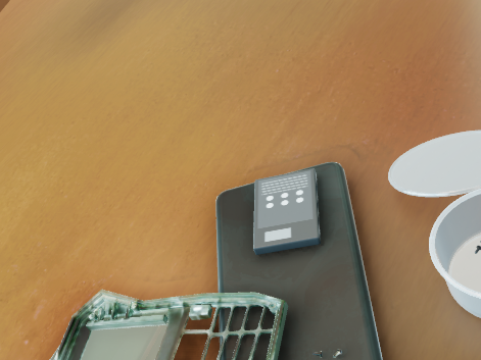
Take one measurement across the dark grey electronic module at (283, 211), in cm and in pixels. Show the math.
Actual size ≈ 3.5 cm
Edges: (254, 213), (318, 209)
Size in the image = √((318 - 254)² + (213 - 209)²) = 64 px
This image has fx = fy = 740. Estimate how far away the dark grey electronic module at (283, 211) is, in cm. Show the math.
Depth = focal length × actual size / size in the image = 740 × 3.5 / 64 = 40.5 cm
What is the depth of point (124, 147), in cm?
51.7
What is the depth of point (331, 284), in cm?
36.3
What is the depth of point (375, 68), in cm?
49.3
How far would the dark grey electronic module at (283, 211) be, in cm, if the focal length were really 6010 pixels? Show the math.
Depth = focal length × actual size / size in the image = 6010 × 3.5 / 64 = 328.7 cm
